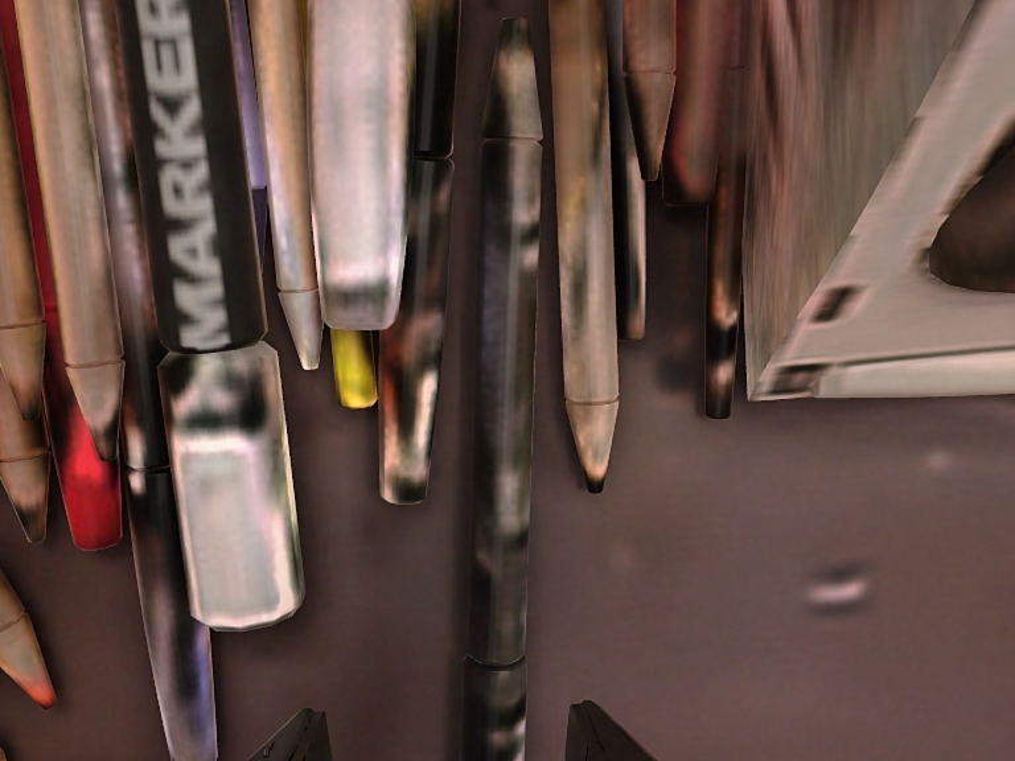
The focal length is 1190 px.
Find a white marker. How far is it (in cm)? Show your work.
Position in the image: (381, 122)
Edge pixels: (308, 165), (412, 165)
Size in the image = 412 - 308 = 104 px
Actual size ≈ 1.5 cm
Depth = focal length * actual size / size in the image = 1190 * 1.5 / 104 = 17.2 cm
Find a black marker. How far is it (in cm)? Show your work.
Position in the image: (208, 189)
Edge pixels: (157, 318), (265, 305)
Size in the image = sqrt((265 - 157)^2 + (318 - 305)^2) = 109 px
Actual size ≈ 1.5 cm
Depth = focal length * actual size / size in the image = 1190 * 1.5 / 109 = 16.4 cm
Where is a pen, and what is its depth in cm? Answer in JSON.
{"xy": [501, 268], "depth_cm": 17.8}
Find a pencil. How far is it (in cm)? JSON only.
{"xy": [591, 217], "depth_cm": 17.8}
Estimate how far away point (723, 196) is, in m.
0.181
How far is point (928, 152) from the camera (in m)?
0.112
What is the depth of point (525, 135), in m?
0.175
